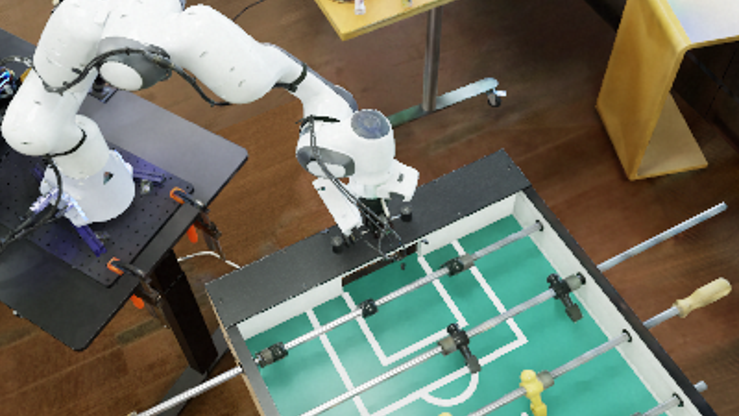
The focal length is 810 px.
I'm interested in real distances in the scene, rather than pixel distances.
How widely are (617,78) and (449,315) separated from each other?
4.588ft

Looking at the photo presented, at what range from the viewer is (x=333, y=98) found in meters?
1.512

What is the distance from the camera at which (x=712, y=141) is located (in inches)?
116.24

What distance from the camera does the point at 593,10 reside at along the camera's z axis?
331.2cm

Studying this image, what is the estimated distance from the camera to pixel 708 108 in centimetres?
293.6

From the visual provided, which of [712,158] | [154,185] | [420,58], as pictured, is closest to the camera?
[154,185]

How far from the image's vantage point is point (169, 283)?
78.53 inches

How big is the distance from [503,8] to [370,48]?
1.917 ft

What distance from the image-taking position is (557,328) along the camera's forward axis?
1740mm

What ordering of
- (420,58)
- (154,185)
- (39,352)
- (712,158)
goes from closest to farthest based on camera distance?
(154,185) → (39,352) → (712,158) → (420,58)

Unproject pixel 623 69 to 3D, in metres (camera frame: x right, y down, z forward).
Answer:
(0.837, -0.458, 2.739)

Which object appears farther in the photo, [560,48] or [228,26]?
[560,48]

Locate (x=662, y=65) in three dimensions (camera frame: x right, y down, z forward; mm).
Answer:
(867, -422, 2466)

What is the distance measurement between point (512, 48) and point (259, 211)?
3.976ft

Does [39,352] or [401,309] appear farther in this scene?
[39,352]

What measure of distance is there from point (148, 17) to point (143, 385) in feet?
4.935

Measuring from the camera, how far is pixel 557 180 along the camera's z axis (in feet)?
9.414

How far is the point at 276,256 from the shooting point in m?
1.719

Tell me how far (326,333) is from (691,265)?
57.50 inches

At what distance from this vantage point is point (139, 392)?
2448 millimetres

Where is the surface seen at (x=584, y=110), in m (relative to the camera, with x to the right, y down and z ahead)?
(0.791, -0.361, 3.047)

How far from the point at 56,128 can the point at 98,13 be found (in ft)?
0.918
